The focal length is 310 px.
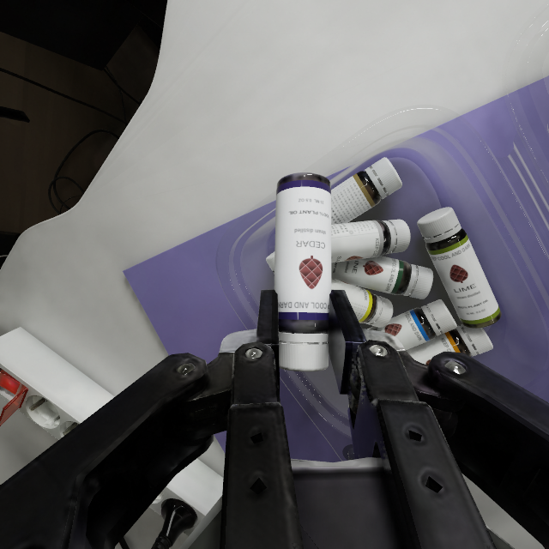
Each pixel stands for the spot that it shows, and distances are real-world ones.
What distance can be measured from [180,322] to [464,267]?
225 mm

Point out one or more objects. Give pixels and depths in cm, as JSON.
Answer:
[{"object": "white bottle", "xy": [300, 201], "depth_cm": 12.3}, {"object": "black plug", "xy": [184, 517], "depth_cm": 29.7}]

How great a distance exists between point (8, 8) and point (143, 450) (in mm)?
649

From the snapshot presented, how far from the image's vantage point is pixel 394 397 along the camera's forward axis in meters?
0.072

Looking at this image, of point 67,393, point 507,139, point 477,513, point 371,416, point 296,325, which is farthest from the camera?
point 67,393

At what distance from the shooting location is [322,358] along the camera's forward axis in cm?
11.8

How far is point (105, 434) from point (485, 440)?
9.2 cm

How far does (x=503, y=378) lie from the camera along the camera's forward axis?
7.8 centimetres

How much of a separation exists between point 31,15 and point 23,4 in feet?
0.061

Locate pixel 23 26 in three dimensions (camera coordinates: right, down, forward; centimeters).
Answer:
(-38.0, -37.6, 47.1)

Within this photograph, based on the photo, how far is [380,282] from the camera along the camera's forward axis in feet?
0.665

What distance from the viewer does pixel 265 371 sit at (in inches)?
3.18

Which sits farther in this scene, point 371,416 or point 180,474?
point 180,474

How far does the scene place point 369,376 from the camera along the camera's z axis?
79mm

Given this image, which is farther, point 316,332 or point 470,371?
point 316,332

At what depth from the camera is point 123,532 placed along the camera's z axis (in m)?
0.070

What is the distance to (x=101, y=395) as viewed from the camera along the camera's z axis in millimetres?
327

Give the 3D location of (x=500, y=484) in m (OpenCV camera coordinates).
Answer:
(0.054, 0.050, 0.074)
